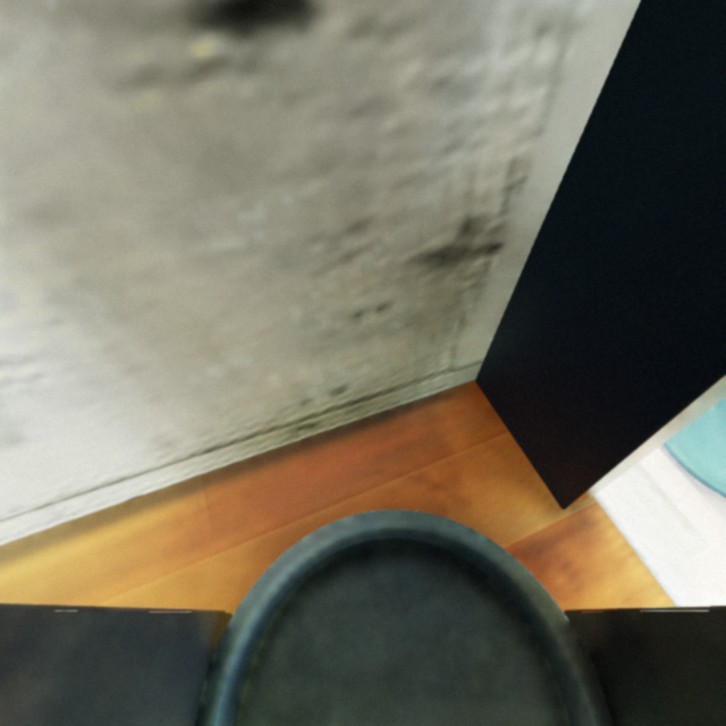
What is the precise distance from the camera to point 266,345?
8.3cm

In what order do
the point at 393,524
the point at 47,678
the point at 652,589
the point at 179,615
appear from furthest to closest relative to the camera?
the point at 652,589, the point at 393,524, the point at 179,615, the point at 47,678

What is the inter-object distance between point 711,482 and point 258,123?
0.152m

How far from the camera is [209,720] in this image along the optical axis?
0.059 metres

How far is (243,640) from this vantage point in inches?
2.58

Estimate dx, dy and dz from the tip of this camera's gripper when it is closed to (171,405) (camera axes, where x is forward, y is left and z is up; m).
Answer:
(0.011, 0.049, 0.044)

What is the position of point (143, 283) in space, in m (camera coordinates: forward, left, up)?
(0.061, 0.035, 0.013)

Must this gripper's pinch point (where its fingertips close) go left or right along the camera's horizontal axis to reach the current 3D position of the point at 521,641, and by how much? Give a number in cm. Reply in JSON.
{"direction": "right", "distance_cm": 2.4}

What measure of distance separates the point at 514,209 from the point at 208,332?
67 millimetres

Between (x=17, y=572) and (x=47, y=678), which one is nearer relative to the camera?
(x=47, y=678)

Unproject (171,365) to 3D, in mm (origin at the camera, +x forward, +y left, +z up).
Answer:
(78, 39, -1)

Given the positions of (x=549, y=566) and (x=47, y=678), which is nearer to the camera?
(x=47, y=678)

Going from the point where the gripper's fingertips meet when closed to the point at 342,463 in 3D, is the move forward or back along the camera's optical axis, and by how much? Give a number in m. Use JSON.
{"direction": "forward", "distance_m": 0.045}

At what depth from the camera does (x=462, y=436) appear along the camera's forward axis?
0.127 metres

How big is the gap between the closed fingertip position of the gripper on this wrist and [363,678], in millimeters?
11

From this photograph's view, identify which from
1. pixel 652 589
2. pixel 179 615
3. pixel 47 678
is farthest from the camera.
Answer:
pixel 652 589

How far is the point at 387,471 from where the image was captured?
0.120 metres

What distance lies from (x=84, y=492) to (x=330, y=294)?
86 mm

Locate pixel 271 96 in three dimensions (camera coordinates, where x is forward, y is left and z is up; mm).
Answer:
(48, 11, 33)

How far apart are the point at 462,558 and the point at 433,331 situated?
5.5cm

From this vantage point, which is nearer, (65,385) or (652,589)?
(65,385)

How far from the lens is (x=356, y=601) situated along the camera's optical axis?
7.4cm

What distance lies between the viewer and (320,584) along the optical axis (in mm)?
76

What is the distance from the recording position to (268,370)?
9.0 centimetres

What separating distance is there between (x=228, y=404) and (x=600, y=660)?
8.8 cm

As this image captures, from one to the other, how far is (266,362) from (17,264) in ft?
0.149

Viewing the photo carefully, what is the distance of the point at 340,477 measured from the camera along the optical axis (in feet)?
0.390
